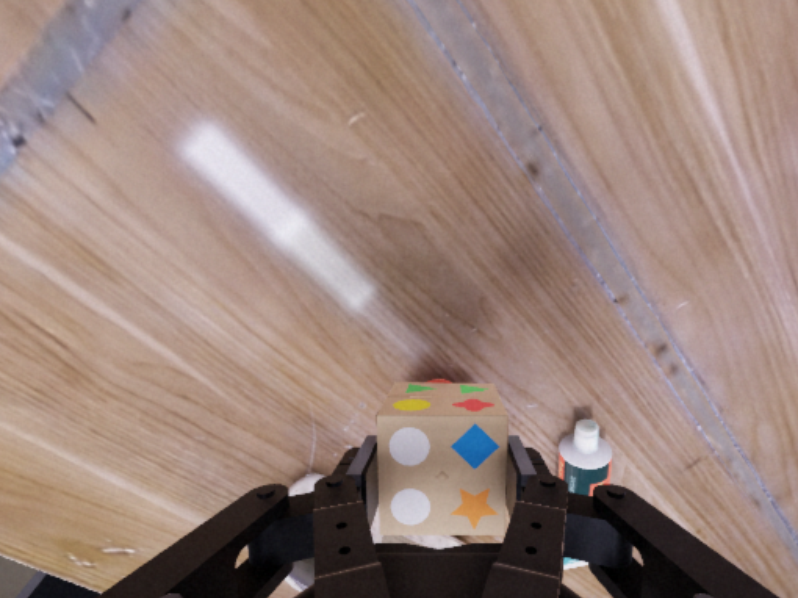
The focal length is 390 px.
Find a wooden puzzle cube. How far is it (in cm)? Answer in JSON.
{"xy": [424, 451], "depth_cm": 14.4}
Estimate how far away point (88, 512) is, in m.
0.281
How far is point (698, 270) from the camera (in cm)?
27.8
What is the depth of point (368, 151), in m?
0.213
